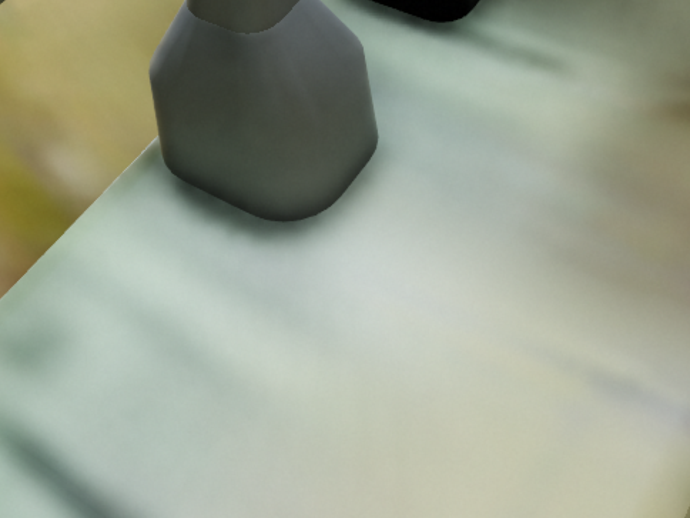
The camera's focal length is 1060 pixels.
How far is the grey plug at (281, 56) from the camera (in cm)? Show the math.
Real size ≈ 2.5 cm
Edge pixels: (149, 78), (360, 43)
Apparent size = sqrt((360 - 149)^2 + (78 - 43)^2) = 214 px
Depth = focal length * real size / apparent size = 1060 * 2.5 / 214 = 12.4 cm
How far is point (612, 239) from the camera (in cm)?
11.8
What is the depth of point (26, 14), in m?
0.214
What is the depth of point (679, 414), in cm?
10.3
